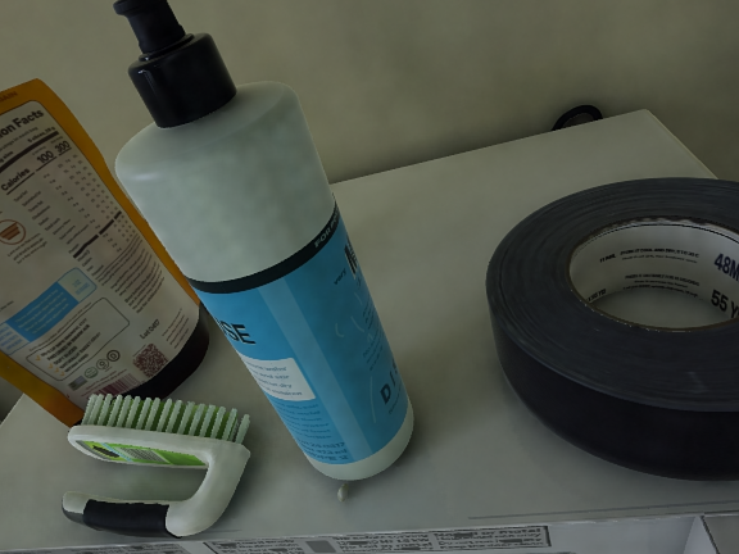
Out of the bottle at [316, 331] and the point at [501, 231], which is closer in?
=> the bottle at [316, 331]
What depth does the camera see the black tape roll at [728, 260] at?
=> 0.240 m
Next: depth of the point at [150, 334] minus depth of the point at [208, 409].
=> 0.048 m
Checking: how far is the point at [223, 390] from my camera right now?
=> 0.310 m
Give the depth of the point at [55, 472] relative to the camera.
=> 0.294 m
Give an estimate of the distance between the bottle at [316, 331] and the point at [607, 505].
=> 0.139 m
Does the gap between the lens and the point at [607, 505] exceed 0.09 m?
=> yes
